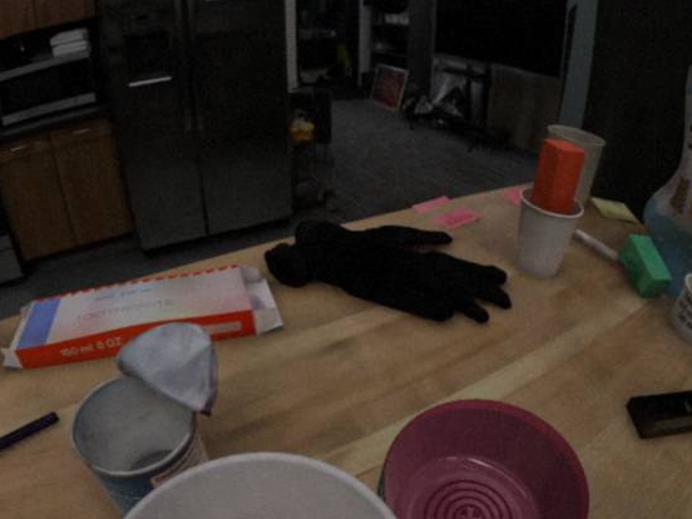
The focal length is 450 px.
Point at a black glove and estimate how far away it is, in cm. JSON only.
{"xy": [371, 275], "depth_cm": 47.2}
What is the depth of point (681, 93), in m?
0.625
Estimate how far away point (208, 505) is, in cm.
12.0
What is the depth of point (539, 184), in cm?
45.7
